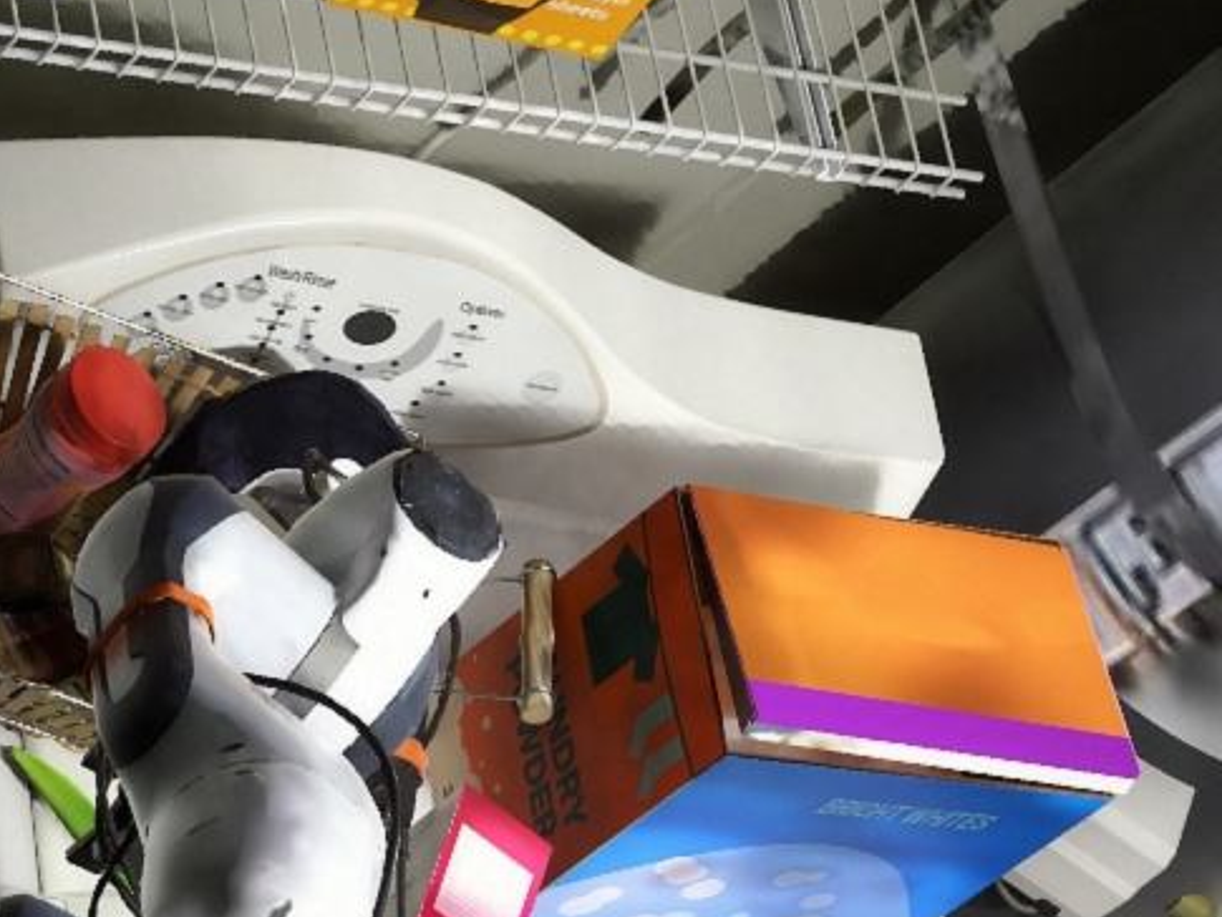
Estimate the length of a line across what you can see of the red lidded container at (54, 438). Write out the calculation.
Physical size: about 5.9 cm
Edge pixels: (26, 410), (101, 485)
Apparent size = sqrt((101 - 26)^2 + (485 - 410)^2) = 106 px
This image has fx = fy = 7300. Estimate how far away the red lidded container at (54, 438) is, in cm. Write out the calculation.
Distance = focal length * physical size / apparent size = 7300 * 5.9 / 106 = 406.3 cm
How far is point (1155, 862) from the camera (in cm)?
464.8
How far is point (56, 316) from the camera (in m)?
4.109
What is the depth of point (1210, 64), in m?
4.579
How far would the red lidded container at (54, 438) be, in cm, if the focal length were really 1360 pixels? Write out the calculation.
Distance = focal length * physical size / apparent size = 1360 * 5.9 / 106 = 75.7 cm
